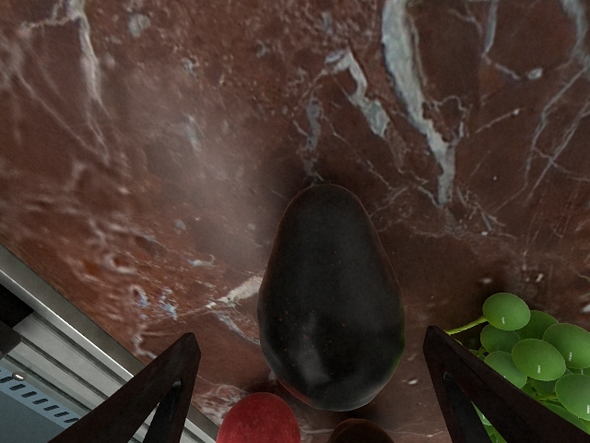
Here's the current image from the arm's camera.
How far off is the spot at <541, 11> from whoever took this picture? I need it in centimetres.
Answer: 8.1
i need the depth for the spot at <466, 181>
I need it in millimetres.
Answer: 109
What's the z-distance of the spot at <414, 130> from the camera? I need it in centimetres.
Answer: 10.1
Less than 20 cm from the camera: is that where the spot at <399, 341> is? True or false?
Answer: true
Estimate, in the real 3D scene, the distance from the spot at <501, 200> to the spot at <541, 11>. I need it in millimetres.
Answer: 70
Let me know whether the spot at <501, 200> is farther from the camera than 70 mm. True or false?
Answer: true
